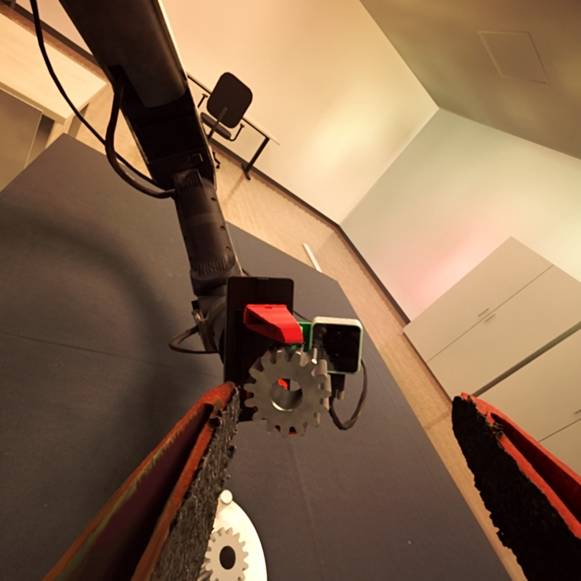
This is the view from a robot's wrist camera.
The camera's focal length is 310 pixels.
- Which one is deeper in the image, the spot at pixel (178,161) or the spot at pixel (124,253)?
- Probably the spot at pixel (124,253).
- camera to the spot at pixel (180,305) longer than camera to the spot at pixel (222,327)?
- yes
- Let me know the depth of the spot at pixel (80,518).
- About 25.6 cm.
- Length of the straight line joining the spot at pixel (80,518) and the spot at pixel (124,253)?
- approx 38.1 cm
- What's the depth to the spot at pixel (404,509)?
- About 50.7 cm.
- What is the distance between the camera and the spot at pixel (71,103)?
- About 39.0 cm from the camera.
